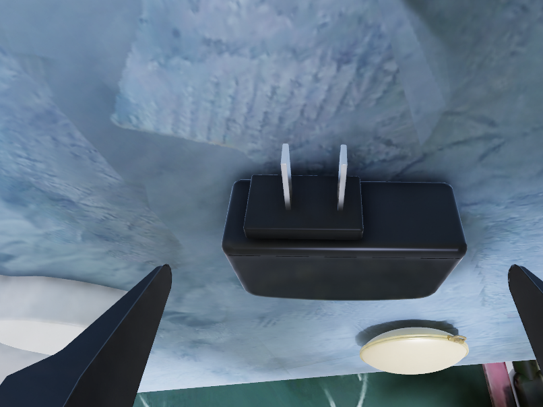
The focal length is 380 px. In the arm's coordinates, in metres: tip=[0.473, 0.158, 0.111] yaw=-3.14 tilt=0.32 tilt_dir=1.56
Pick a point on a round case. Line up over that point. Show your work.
Round case: at (418, 350)
Spot straight below the gripper: (337, 193)
Error right in the image ≈ 0.042 m
Error up in the image ≈ -0.100 m
Image right, in the arm's axes = (cos(yaw), sin(yaw)) = (cos(-3.14), sin(-3.14)) = (-1.000, -0.002)
Image up, in the arm's axes = (-sin(yaw), cos(yaw)) = (0.002, -1.000)
Move = error right * image right + error up * image up = 0.042 * (-1.000, -0.002) + (-0.100) * (0.002, -1.000) = (-0.042, 0.100) m
Goal = tip + move = (0.473, 0.158) + (-0.042, 0.100) = (0.431, 0.258) m
Length of the move = sqrt((-0.042)^2 + 0.100^2) = 0.108 m
Lined up already (within 0.02 m)? 0.108 >= 0.02, so no
